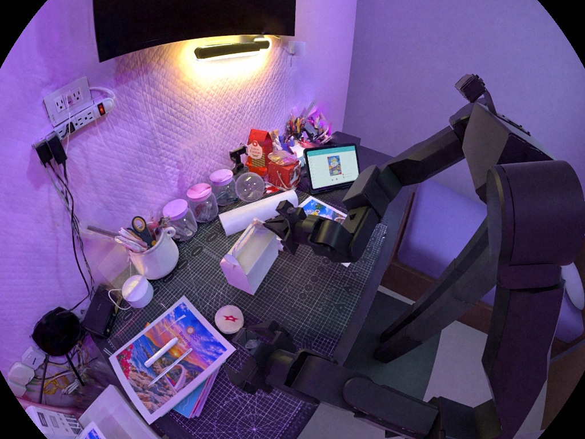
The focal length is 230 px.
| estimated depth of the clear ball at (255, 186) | 84 cm. |
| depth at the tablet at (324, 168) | 94 cm. |
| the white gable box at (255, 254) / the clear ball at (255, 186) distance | 36 cm. |
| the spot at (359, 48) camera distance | 137 cm. |
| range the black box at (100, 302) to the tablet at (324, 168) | 98 cm. |
